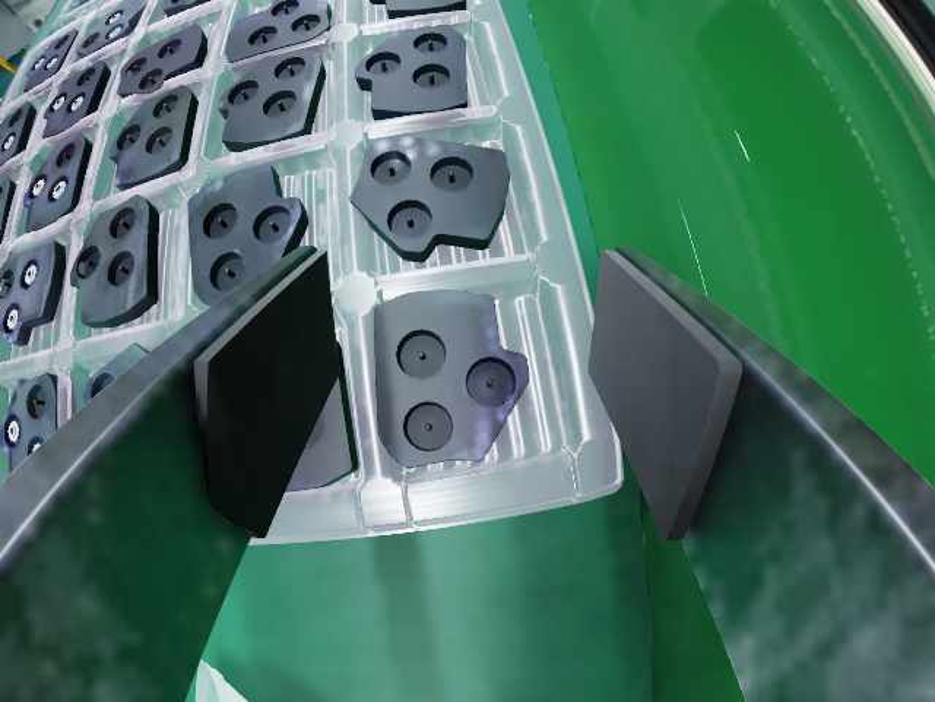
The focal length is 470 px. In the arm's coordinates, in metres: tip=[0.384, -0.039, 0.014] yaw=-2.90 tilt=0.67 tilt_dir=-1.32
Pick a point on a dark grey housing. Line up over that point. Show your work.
Dark grey housing: at (428, 337)
Spot straight below the gripper: (465, 342)
Gap right in the picture ≈ -0.011 m
Gap up in the picture ≈ 0.003 m
Picture right, in the arm's axes = (cos(yaw), sin(yaw)) = (cos(-2.90), sin(-2.90)) = (-0.971, -0.239)
Picture up, in the arm's axes = (-sin(yaw), cos(yaw)) = (0.239, -0.971)
Move = gap right · picture right + gap up · picture up = -0.011 · (-0.971, -0.239) + 0.003 · (0.239, -0.971) = (0.011, 0.000) m
Goal = tip + move = (0.384, -0.039) + (0.011, 0.000) = (0.395, -0.039) m
Length of the move = √(0.011² + 0.000²) = 0.011 m
Lined up before the move (within 0.02 m)? 0.011 < 0.02, so yes
